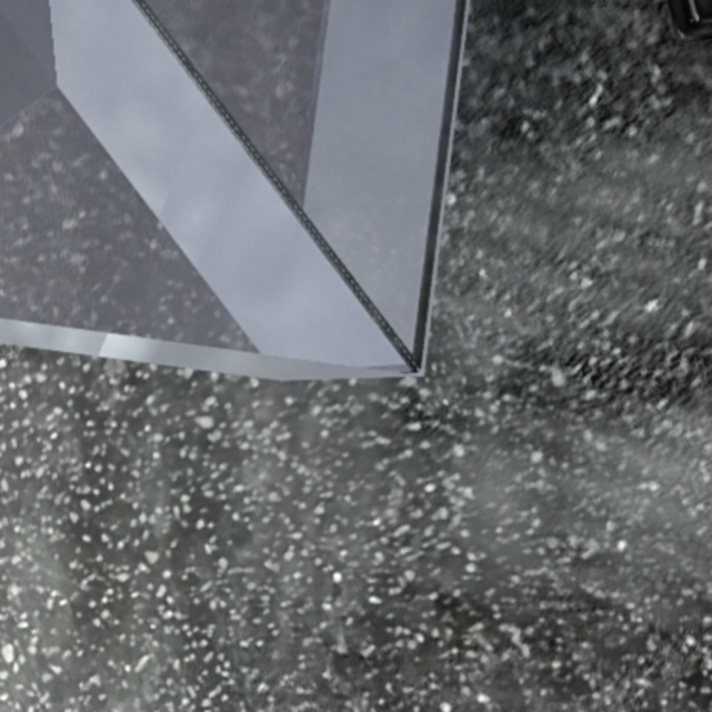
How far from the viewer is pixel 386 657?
36.9cm

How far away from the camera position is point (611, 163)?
1.271 feet

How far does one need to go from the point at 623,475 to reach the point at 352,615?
0.091 metres

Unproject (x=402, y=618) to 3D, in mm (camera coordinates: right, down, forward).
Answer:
(13, 76, 371)

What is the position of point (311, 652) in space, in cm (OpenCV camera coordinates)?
(-1.3, 8.5, 36.5)

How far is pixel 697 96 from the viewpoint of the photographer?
39.4 centimetres

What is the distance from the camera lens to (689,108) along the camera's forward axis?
393 mm

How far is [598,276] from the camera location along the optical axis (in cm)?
38.6

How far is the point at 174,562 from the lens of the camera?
357 millimetres

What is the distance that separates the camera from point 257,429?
0.363 metres

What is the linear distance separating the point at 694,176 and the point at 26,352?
205 millimetres

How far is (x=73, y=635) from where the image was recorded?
1.150 feet

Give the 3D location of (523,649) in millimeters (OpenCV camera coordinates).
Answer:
(48, 86, 378)

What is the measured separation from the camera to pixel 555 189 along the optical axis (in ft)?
1.259
